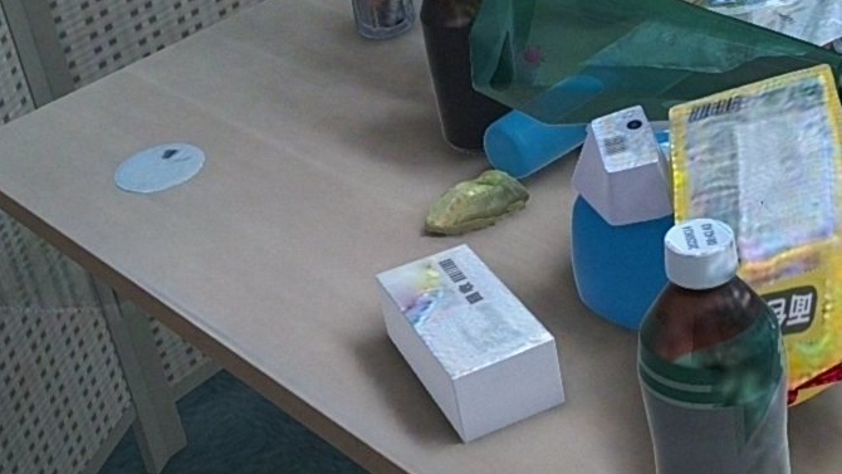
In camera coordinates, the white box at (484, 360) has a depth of 94.5 centimetres.
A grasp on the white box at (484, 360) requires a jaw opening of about 8.0 centimetres.
